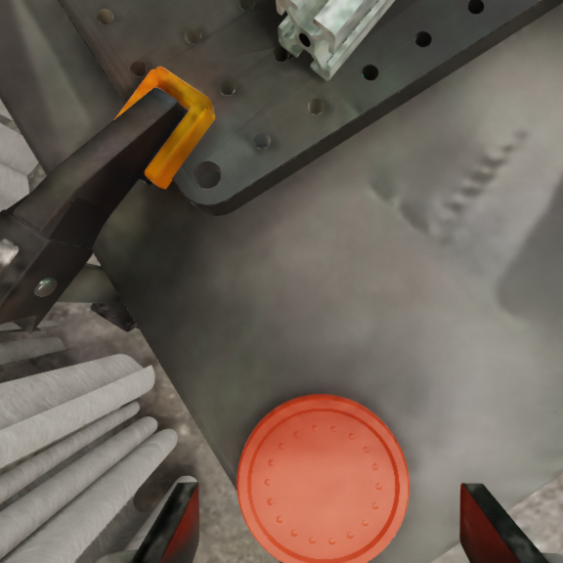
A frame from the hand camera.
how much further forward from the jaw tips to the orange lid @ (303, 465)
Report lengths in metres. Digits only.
0.011
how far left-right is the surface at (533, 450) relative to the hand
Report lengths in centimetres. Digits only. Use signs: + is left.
-8.8
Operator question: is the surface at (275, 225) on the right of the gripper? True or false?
False.
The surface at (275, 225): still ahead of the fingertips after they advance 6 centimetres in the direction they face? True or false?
False.
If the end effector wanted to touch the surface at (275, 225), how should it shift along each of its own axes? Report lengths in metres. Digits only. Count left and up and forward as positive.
[0.019, 0.098, 0.028]
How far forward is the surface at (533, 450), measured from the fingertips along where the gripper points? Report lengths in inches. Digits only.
0.7
